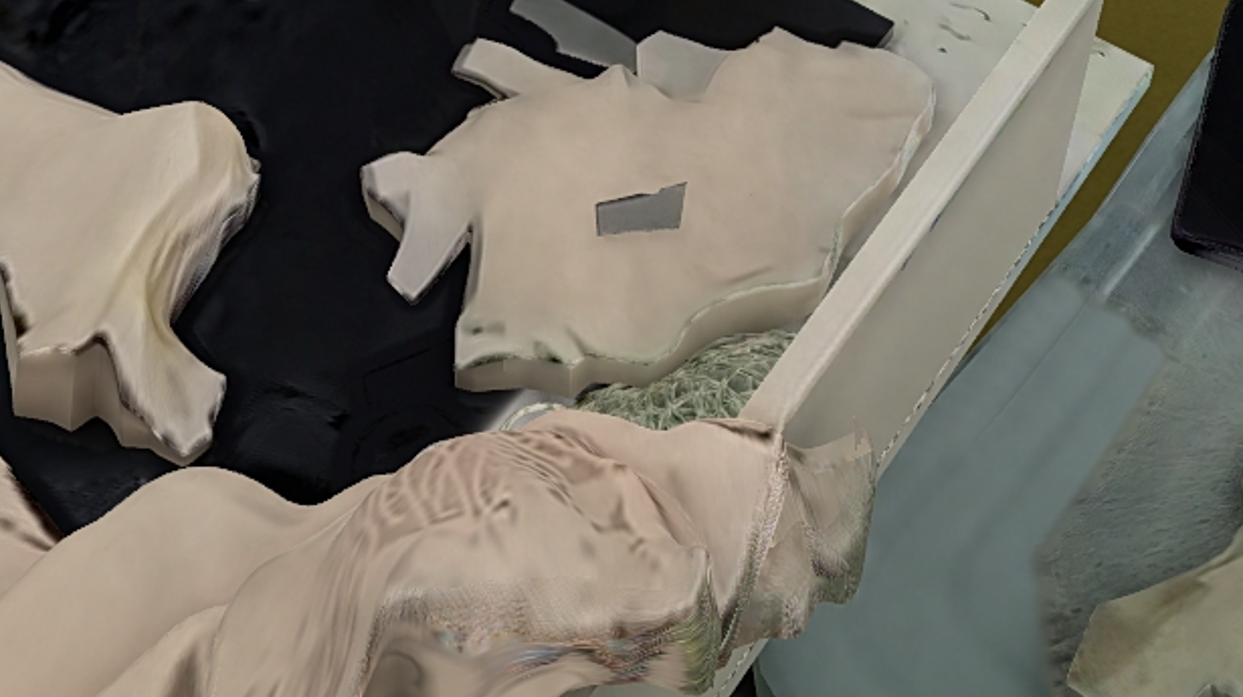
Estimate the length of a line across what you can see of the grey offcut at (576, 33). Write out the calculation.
True size ≈ 6.5 cm
Edge pixels: (513, 2), (636, 63)
Size in pixels = sqrt((636 - 513)^2 + (63 - 2)^2) = 137 px
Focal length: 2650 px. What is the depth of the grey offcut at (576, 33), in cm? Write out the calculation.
Distance = focal length * true size / size in pixels = 2650 * 6.5 / 137 = 125.7 cm
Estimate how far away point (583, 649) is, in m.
0.801
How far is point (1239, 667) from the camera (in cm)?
107.9
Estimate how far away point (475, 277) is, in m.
1.093
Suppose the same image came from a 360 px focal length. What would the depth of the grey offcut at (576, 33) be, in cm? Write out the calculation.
Distance = focal length * true size / size in pixels = 360 * 6.5 / 137 = 17.1 cm
